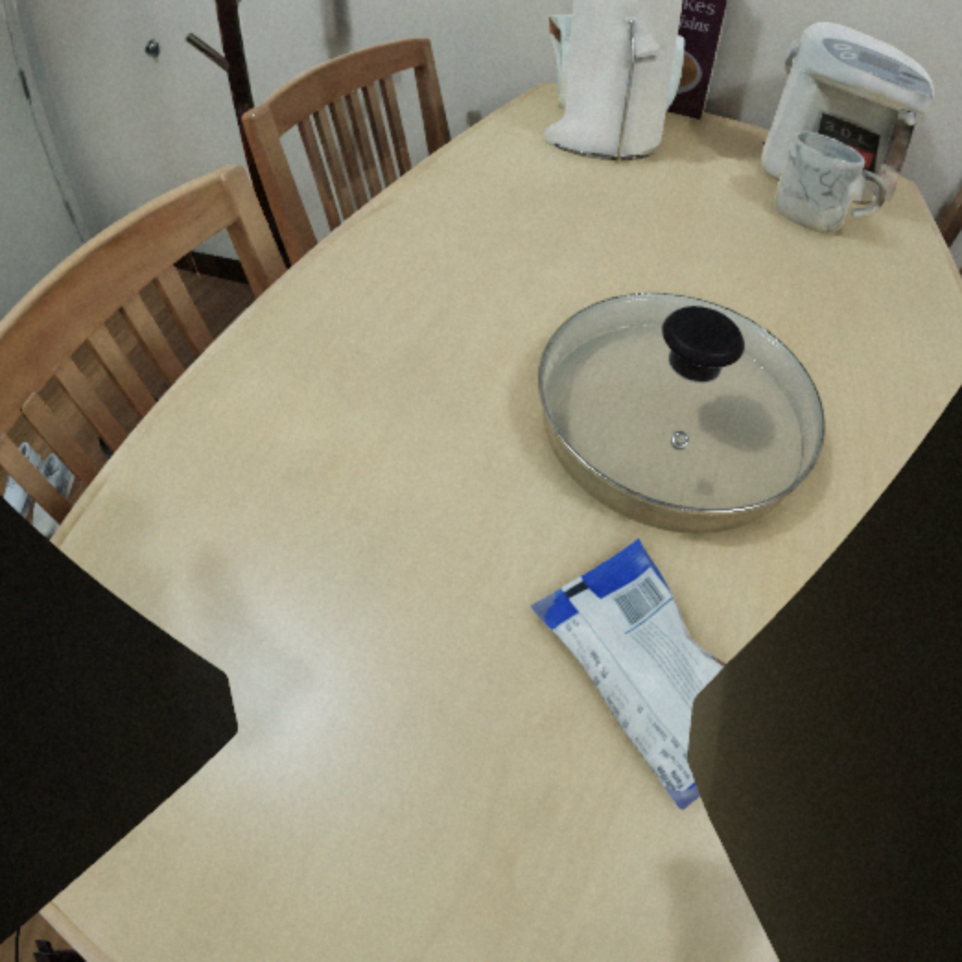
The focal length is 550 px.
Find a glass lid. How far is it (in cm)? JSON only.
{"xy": [660, 408], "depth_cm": 33.4}
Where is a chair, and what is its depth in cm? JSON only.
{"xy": [268, 129], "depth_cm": 58.2}
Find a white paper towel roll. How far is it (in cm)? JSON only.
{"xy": [605, 34], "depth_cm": 55.9}
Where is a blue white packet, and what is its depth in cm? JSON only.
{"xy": [660, 677], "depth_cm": 25.5}
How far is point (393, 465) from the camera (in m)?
0.355
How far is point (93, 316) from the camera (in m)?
0.357
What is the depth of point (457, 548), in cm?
32.1
